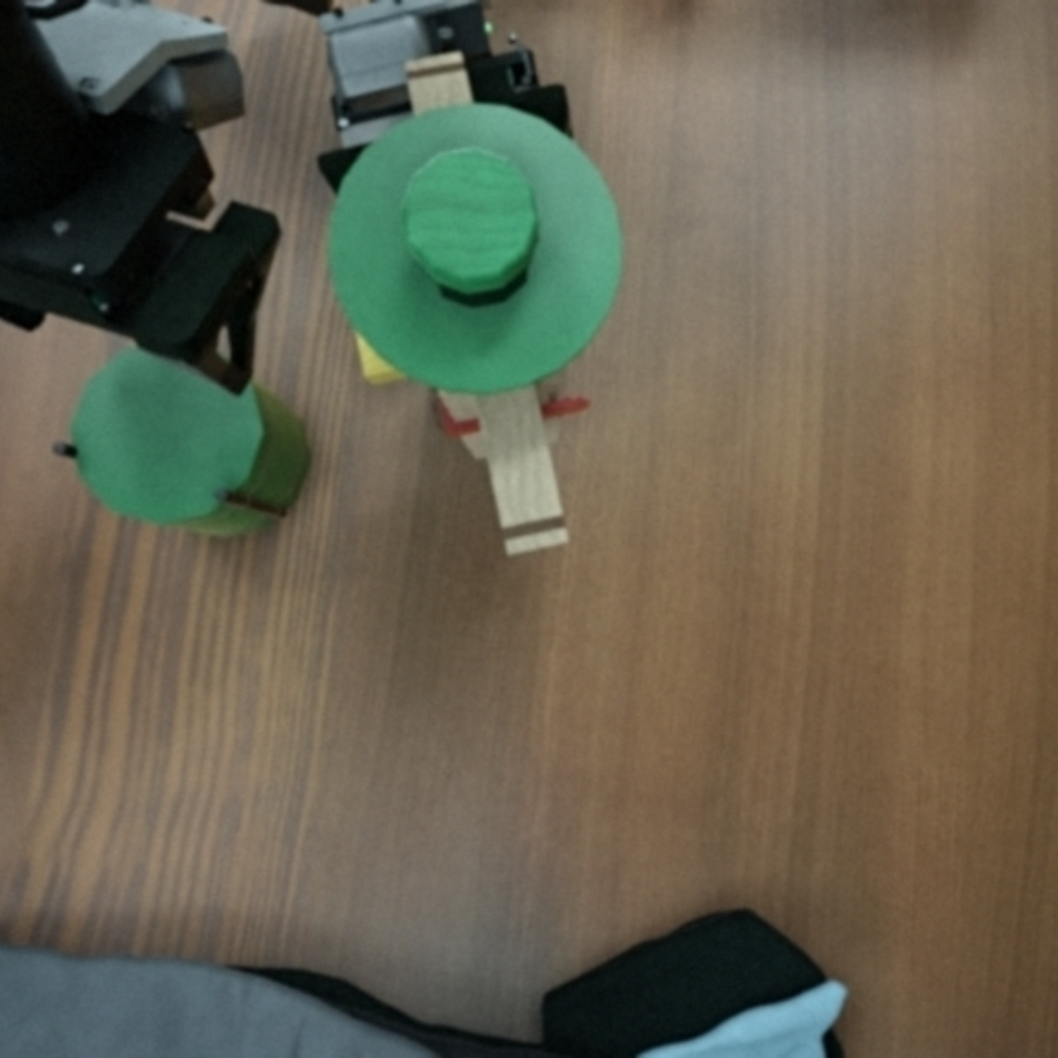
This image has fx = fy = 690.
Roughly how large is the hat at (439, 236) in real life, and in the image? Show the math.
Physical size ~ 9.4 cm
Edge pixels: (334, 202), (615, 295)
Size in pixels = sqrt((615 - 334)**2 + (295 - 202)**2) = 296 px
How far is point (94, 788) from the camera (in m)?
0.378
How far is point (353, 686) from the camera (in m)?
0.388
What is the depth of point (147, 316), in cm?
21.8
